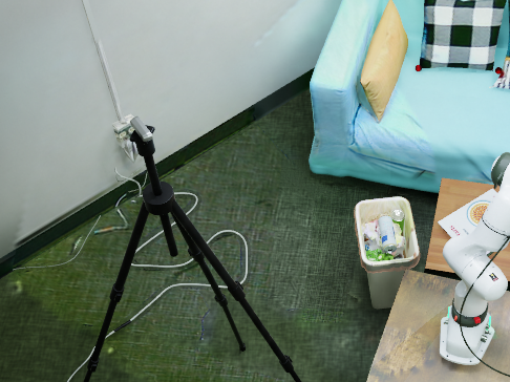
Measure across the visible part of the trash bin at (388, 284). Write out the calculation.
Actual size ≈ 23.7 cm
Edges: (360, 256), (418, 246)
Apparent size = √((418 - 360)² + (256 - 246)²) = 59 px
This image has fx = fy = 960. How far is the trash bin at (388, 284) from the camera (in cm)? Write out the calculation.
Depth = focal length · actual size / apparent size = 960 · 23.7 / 59 = 385.6 cm
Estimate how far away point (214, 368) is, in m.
3.968
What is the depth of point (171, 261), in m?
4.302
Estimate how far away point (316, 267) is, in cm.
424.8
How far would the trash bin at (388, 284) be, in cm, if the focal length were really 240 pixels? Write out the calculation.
Depth = focal length · actual size / apparent size = 240 · 23.7 / 59 = 96.4 cm
